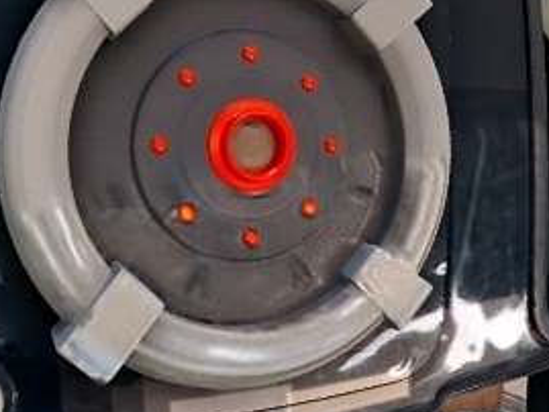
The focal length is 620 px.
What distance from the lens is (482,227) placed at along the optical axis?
12.9 cm

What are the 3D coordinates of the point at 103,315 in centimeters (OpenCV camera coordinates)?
(-2.4, 1.6, 8.5)

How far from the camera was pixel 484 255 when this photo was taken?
0.427 feet

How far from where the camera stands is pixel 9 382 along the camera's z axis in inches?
3.56

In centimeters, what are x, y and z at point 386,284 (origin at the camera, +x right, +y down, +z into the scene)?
(2.0, 1.4, 10.7)

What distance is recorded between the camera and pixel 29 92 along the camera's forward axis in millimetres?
81

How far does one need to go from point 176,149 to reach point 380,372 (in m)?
0.060

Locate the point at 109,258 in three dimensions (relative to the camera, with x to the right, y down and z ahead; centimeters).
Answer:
(-2.6, 0.9, 9.4)

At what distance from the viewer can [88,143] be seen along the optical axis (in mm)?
91

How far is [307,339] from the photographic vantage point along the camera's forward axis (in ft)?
0.335

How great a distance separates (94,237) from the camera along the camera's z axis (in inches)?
3.66

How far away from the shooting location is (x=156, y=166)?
0.310ft

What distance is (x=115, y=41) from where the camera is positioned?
0.091 metres
